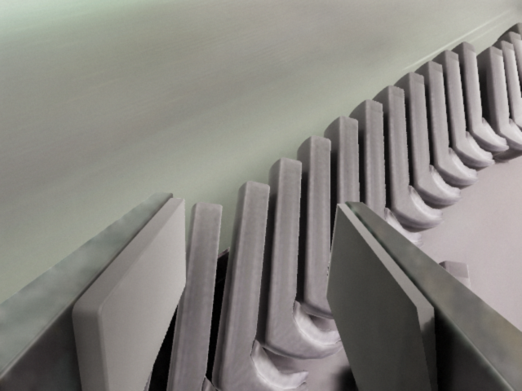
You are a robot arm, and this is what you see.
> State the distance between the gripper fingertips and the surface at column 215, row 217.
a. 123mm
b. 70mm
b
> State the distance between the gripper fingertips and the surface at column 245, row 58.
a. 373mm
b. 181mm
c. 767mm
a
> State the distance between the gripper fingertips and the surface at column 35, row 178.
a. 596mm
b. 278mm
b
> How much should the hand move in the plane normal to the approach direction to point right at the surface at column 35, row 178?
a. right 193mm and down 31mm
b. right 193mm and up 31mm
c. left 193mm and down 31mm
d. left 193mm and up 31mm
c
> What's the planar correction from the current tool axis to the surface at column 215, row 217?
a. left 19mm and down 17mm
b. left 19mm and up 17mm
a
